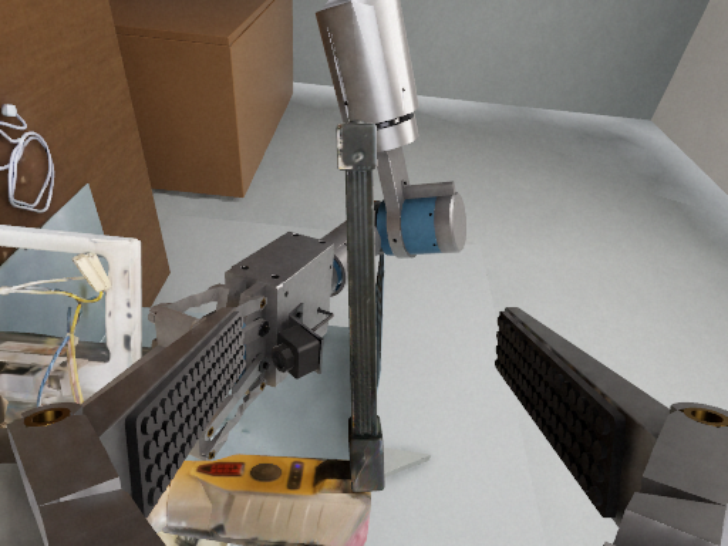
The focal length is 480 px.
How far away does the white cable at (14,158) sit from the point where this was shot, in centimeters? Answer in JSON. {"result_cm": 60.2}
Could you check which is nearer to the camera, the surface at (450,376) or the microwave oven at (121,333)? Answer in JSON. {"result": "microwave oven at (121,333)"}
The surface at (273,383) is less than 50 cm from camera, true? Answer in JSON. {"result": true}
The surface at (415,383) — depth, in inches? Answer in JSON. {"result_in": 39.2}
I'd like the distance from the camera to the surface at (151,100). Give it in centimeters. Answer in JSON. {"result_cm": 126.3}
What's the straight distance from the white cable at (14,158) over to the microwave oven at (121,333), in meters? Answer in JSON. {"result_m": 0.399}
